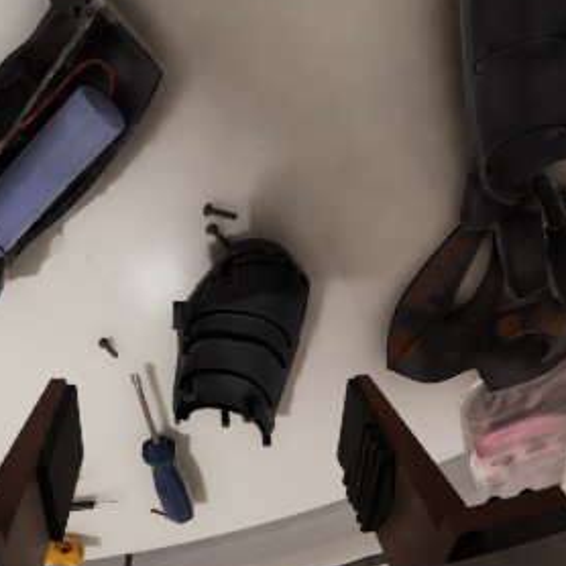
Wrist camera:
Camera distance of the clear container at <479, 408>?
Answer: 266 mm.
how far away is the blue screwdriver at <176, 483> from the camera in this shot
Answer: 274 mm.
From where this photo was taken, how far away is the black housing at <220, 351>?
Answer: 233 mm.
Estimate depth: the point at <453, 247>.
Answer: 214 mm.
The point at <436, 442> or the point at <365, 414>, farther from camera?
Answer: The point at <436, 442>.
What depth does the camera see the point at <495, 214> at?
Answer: 200 mm.
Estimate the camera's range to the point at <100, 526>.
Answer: 335 mm.
